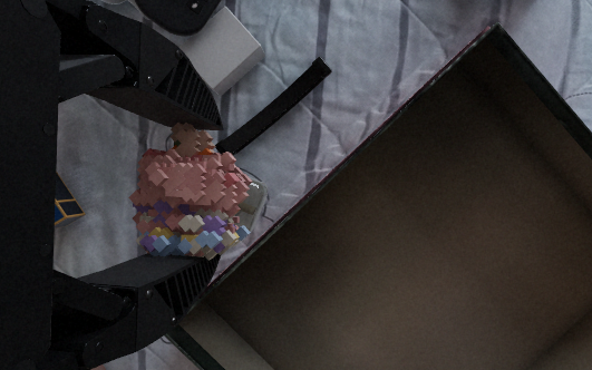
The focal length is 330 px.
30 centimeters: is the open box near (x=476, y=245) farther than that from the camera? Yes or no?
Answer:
no
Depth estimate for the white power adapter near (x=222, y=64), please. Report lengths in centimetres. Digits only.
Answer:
24.3
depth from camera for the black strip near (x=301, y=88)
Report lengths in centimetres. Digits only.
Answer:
24.8
